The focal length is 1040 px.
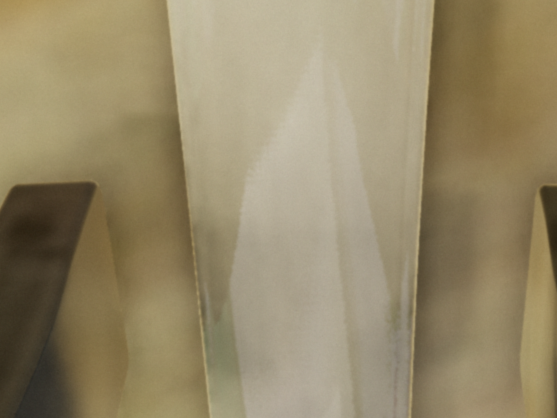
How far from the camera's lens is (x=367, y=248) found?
82 mm

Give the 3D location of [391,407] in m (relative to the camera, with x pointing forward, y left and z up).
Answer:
(0.095, -0.010, -0.018)

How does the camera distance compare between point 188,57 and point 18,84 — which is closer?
point 188,57

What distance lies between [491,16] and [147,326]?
0.051 meters

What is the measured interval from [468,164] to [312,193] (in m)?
0.029

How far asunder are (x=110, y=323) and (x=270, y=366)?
14 mm

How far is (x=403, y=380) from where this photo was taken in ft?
0.308

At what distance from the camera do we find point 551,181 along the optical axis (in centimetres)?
10.2

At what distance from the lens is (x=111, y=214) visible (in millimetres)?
108

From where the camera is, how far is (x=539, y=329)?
82mm

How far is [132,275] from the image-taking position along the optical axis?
0.112 meters

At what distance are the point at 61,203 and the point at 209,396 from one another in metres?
0.024

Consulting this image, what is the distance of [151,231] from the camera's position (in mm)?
109

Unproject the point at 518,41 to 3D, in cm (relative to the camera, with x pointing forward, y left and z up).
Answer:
(9.4, -2.2, 1.5)

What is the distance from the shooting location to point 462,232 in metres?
0.107

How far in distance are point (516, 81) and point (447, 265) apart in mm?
22

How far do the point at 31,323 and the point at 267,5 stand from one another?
0.027 meters

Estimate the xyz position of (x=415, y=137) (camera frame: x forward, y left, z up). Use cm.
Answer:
(7.7, -1.0, 0.5)

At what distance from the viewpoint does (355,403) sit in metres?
0.094
